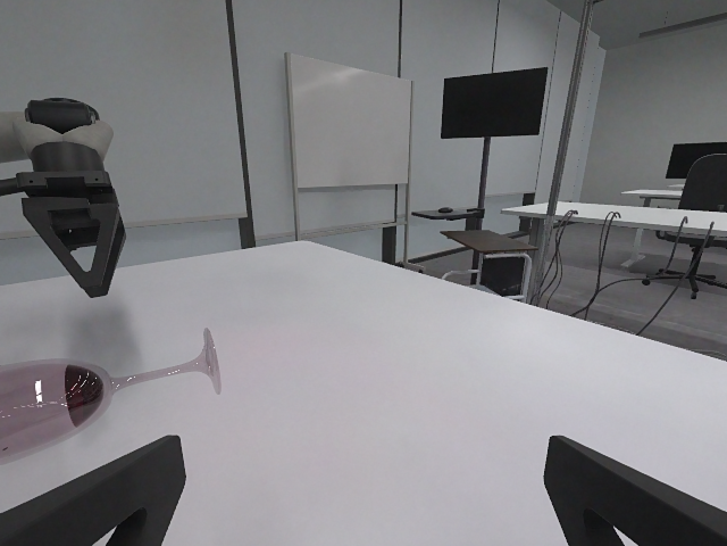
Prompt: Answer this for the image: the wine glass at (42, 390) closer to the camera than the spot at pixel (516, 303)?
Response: Yes.

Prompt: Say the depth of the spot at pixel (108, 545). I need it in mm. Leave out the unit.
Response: 67

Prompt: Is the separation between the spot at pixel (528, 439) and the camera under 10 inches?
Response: No.

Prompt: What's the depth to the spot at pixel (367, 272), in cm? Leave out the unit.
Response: 81.9

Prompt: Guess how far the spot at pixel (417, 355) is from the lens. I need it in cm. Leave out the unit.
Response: 45.4

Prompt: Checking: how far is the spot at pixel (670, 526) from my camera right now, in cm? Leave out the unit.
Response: 5.1

